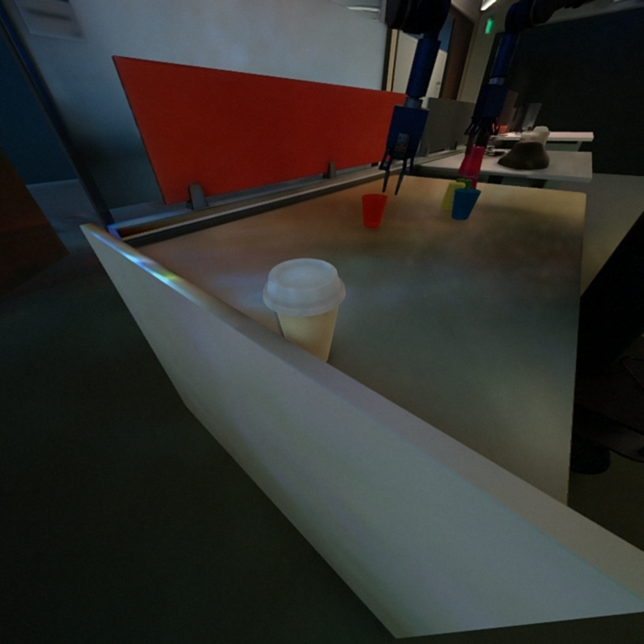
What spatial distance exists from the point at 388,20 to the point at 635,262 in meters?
0.78

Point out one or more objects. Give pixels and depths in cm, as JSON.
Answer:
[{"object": "pinkish-red plastic cup", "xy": [470, 166], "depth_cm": 93.6}, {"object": "paper coffee cup", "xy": [300, 291], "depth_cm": 25.5}, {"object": "blue plastic cup", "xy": [465, 205], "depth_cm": 81.0}, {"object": "red plastic cup", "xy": [370, 201], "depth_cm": 74.5}]

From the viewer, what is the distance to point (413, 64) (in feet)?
1.80

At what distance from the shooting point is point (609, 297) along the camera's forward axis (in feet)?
2.21

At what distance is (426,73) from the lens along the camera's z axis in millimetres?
548

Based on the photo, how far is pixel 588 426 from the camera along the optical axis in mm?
739

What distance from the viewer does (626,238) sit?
638 mm

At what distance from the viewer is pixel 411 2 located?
466 mm

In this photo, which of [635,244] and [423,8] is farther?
[635,244]

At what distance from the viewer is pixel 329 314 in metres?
0.28

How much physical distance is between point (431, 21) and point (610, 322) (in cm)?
83.8

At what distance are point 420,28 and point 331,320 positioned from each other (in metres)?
0.64

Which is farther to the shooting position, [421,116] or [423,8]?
[421,116]

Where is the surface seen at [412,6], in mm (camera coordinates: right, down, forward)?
(168, -584, 470)

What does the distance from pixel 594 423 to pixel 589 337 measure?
9.98 inches

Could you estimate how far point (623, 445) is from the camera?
2.278 ft

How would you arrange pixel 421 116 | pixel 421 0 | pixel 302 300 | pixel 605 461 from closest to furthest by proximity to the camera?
pixel 302 300 → pixel 421 0 → pixel 421 116 → pixel 605 461

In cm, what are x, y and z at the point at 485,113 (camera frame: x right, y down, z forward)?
(54.7, -69.6, 84.8)
